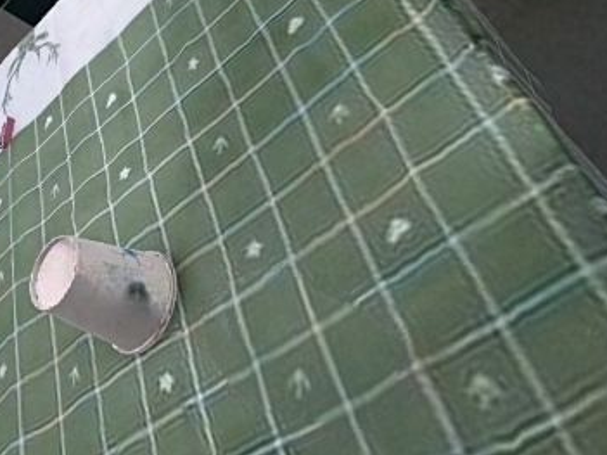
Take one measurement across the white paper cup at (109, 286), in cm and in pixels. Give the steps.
True size ≈ 10.0 cm
Opposite edges: (41, 250), (165, 317)
Size in the image = √((165 - 41)² + (317 - 250)²) = 141 px
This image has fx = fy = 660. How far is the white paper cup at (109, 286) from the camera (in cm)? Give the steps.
Distance = focal length × true size / size in the image = 660 × 10.0 / 141 = 46.8 cm
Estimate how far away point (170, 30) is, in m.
0.619
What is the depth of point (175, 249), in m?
0.505
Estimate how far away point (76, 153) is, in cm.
64.7
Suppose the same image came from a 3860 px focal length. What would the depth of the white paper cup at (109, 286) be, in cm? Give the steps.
Distance = focal length × true size / size in the image = 3860 × 10.0 / 141 = 273.8 cm
